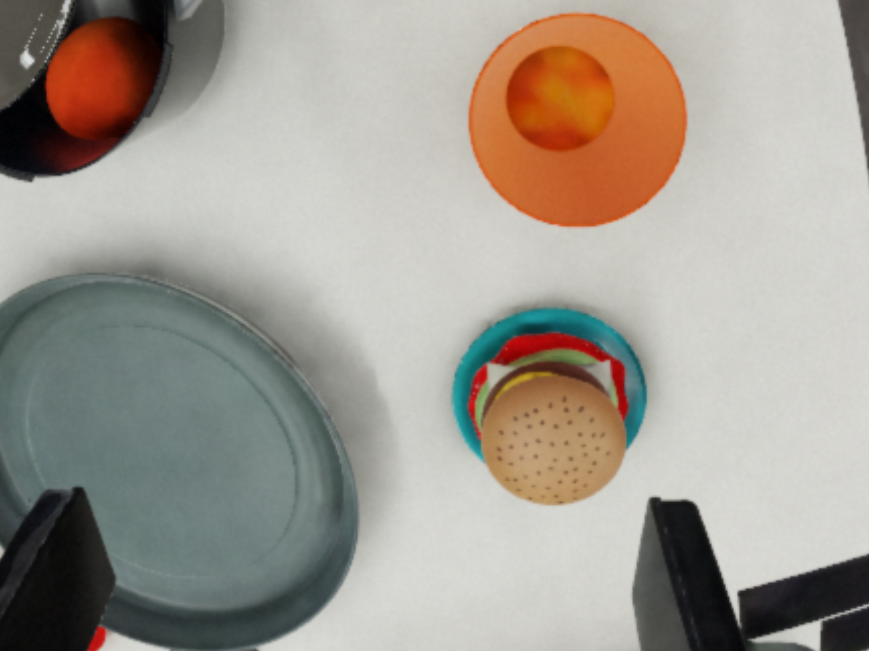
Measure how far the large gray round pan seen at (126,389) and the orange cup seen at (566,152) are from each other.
0.262 m

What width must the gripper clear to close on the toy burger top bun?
0.065 m

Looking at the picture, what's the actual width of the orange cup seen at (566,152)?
0.079 m

